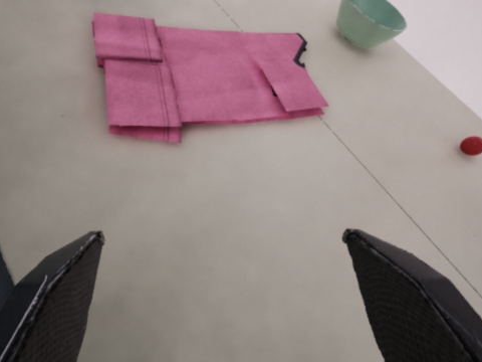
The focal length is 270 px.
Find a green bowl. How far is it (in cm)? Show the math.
Pixel: (366, 26)
Opposite edges: (336, 24), (406, 24)
Apparent size = 406 - 336 = 70 px
Actual size ≈ 12.9 cm
Distance from the camera = focal length * actual size / apparent size = 270 * 12.9 / 70 = 49.8 cm
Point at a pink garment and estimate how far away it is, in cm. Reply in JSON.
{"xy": [140, 56], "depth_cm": 31.3}
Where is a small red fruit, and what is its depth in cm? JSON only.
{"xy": [466, 145], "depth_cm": 45.2}
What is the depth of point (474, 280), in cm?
33.1
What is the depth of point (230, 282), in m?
0.24
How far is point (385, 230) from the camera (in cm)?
32.6
